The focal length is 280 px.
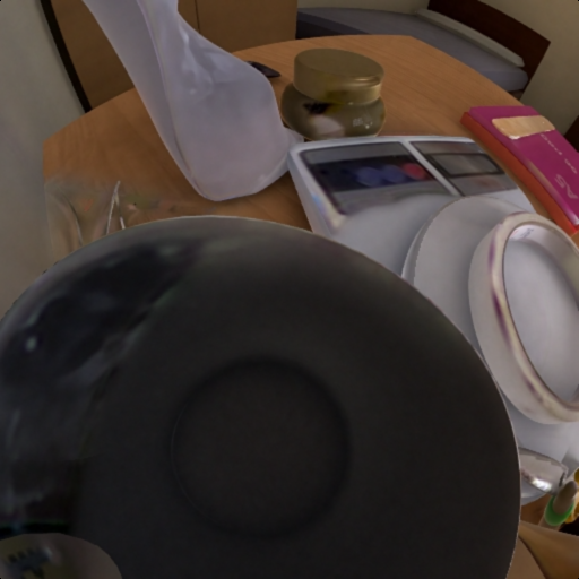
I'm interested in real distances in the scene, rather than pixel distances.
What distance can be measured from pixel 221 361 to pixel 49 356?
6.5 centimetres

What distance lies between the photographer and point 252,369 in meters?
0.11

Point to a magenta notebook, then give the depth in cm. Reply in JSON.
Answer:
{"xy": [561, 164], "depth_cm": 17.4}

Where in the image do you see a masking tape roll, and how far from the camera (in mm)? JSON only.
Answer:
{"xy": [495, 335], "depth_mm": 75}

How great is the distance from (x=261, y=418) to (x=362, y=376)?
0.06 m

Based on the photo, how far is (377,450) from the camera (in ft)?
0.23

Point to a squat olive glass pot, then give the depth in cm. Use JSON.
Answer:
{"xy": [351, 118], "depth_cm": 14.7}

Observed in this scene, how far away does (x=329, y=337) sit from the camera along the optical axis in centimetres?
6.4

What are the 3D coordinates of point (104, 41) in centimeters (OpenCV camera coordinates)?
(-64.0, -85.9, 54.6)

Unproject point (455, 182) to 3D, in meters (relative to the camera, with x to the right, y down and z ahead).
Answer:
(0.098, -0.063, 0.139)

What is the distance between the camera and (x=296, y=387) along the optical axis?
0.355ft

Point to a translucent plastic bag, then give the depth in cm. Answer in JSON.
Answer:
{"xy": [234, 140], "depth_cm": 12.0}

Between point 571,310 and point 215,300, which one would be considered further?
point 571,310

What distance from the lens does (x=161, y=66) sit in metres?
0.06

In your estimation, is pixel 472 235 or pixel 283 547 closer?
pixel 283 547

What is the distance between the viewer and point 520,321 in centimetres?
8.7

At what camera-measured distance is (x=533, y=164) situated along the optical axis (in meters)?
0.16

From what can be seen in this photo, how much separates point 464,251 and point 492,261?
0.066 ft

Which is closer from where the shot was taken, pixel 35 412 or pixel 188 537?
pixel 35 412

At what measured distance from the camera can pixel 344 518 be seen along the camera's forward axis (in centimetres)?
7.0
